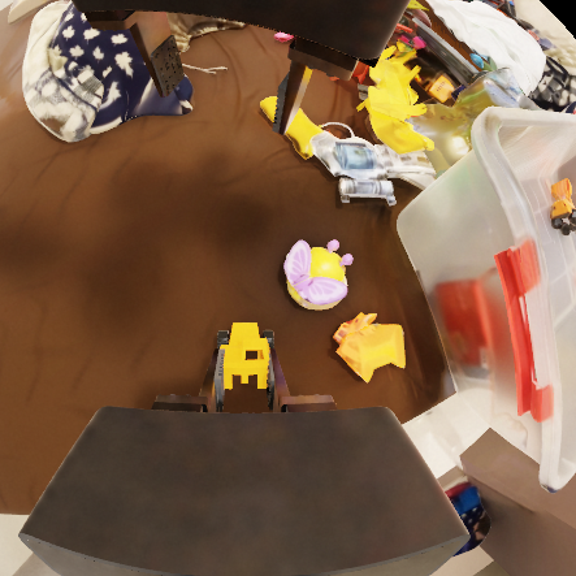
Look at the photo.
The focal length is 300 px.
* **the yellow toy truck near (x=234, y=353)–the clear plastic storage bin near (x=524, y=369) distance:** 0.20 meters
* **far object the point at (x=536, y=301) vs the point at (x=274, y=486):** the point at (x=536, y=301)
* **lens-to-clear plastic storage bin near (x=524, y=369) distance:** 0.15 meters
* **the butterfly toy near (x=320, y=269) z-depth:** 0.25 meters
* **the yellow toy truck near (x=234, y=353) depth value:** 0.19 meters
